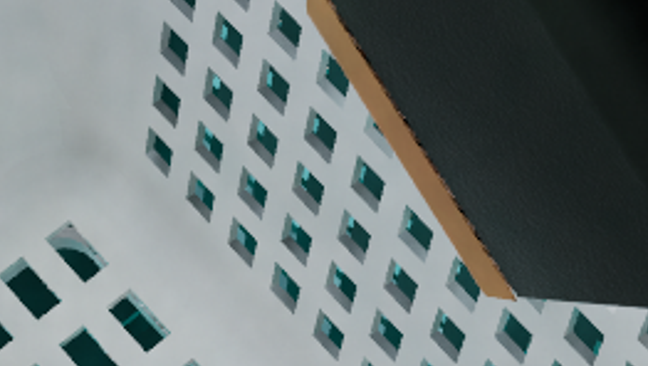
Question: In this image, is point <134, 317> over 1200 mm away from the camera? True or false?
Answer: false

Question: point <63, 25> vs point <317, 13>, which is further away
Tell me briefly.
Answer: The more distant is point <63, 25>.

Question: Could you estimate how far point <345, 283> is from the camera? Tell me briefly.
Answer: Looks like 483 mm.

